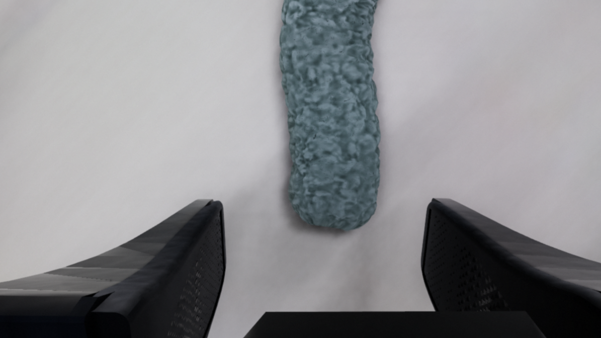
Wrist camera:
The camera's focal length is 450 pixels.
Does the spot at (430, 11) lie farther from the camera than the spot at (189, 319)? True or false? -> true
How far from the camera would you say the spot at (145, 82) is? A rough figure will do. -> 17 cm
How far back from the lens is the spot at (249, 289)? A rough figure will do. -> 17 cm
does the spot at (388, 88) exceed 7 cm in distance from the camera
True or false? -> true
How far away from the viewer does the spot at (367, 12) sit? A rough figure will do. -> 15 cm
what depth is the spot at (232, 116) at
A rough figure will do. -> 17 cm
